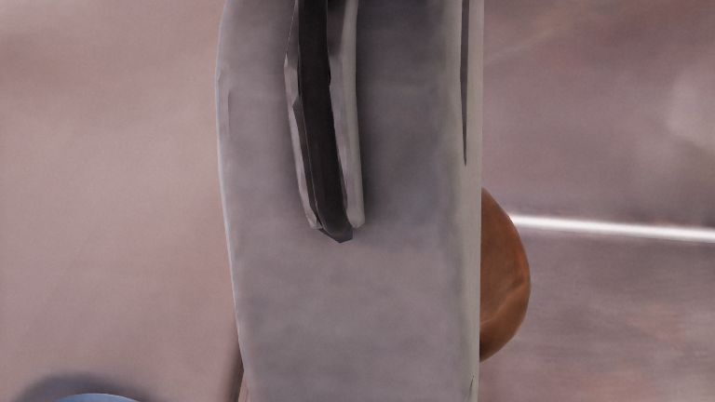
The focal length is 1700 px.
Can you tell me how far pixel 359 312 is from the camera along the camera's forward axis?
0.838 feet

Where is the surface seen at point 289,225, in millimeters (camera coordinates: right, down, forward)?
(-10, 4, 249)

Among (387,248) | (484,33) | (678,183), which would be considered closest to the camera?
(387,248)

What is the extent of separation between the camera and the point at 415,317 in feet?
0.837

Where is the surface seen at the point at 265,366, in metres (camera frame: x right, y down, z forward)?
(-0.014, 0.025, 0.262)

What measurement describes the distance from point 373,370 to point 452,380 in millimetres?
12

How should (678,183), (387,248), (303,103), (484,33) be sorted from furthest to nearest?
(678,183)
(484,33)
(387,248)
(303,103)

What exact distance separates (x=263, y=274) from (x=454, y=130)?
3.6 cm

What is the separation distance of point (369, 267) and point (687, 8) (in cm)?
42.3

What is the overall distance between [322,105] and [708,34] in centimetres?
45.4

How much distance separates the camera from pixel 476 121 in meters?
0.318

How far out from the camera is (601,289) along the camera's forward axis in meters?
0.723

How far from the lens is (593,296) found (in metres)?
0.721

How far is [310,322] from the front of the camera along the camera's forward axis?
25.7 cm

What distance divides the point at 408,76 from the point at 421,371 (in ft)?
0.157

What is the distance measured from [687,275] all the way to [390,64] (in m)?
0.505

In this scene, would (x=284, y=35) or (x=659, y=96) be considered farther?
(x=659, y=96)

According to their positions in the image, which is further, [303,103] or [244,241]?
[244,241]

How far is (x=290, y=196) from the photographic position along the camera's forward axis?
0.812 feet

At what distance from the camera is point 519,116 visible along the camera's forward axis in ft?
2.303

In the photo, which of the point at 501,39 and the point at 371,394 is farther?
the point at 501,39

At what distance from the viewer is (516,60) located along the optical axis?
2.225ft

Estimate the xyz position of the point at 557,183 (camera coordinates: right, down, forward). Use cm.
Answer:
(8.6, -0.7, 73.0)
